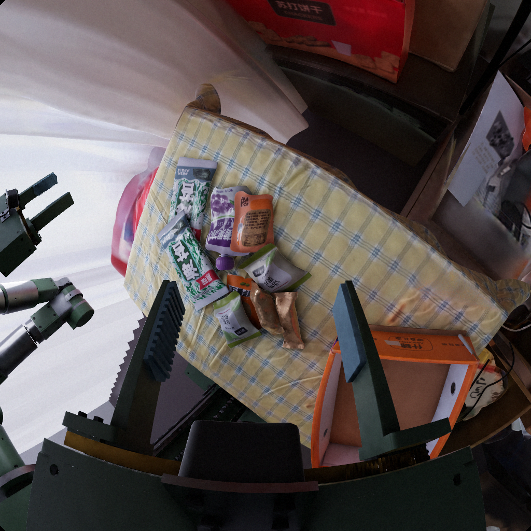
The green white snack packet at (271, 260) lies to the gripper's right.
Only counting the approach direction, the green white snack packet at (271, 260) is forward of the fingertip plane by 16cm.
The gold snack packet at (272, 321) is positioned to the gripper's right.
